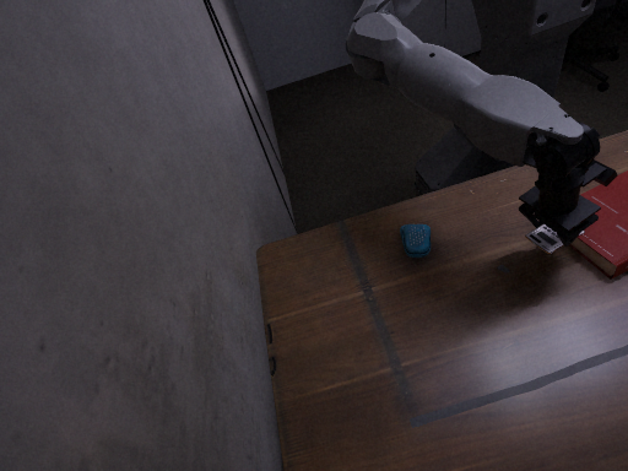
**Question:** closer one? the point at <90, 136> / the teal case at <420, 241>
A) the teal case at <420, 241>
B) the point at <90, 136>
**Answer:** B

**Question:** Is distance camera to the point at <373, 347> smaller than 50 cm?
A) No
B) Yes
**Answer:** A

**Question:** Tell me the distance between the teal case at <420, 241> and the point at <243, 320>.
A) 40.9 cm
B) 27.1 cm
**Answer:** A

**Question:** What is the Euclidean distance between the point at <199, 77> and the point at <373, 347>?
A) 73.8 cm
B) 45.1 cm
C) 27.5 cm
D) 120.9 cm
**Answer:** A

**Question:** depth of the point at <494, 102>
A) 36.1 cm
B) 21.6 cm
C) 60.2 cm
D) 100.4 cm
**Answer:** C

